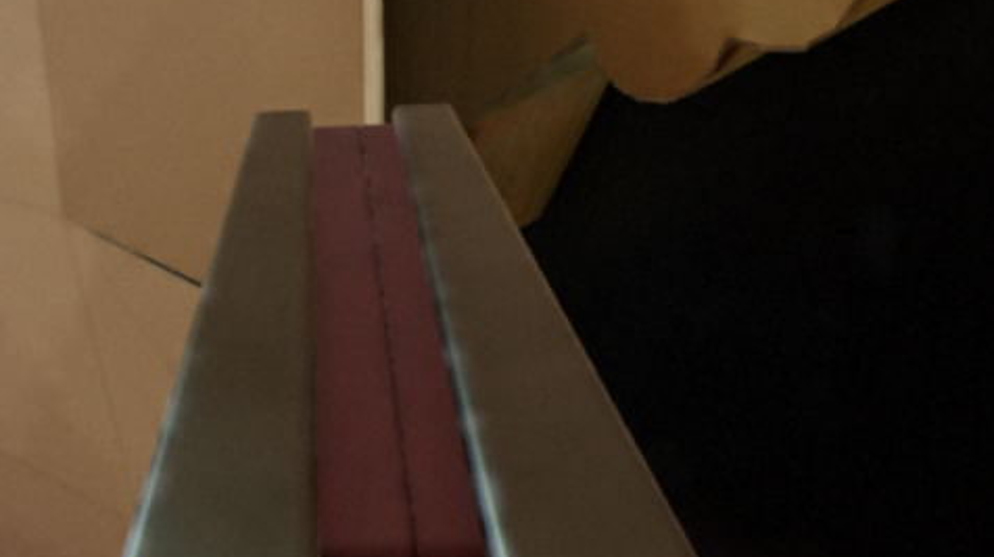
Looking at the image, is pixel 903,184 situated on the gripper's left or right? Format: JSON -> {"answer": "right"}
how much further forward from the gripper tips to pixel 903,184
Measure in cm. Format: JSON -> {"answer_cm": 10.1}
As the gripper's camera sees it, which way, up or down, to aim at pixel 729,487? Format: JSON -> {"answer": "down"}
